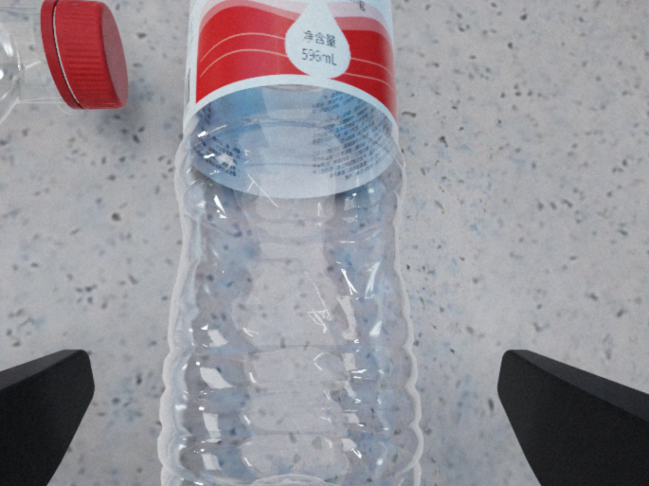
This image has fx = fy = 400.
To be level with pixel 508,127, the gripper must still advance 12 centimetres.
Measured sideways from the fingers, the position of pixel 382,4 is 2 centimetres to the right.
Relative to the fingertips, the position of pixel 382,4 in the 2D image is higher.
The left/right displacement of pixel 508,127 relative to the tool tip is 9 centimetres to the right.
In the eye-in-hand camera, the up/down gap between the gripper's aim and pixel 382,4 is 8 centimetres up.
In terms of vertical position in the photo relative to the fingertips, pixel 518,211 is further up.
